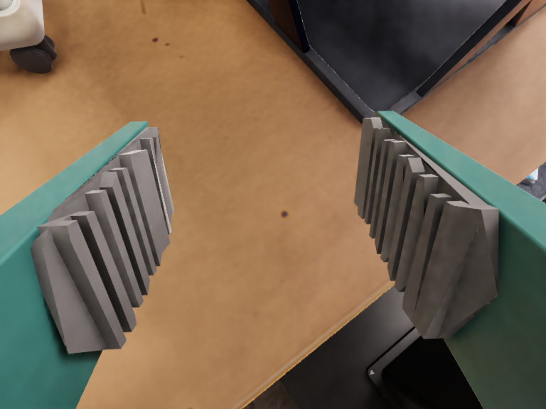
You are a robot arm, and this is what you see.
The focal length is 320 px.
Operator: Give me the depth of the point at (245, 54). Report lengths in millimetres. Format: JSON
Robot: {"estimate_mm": 272}
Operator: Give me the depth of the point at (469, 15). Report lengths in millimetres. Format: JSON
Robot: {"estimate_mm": 282}
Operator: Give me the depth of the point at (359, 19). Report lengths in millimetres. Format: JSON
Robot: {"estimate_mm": 277}
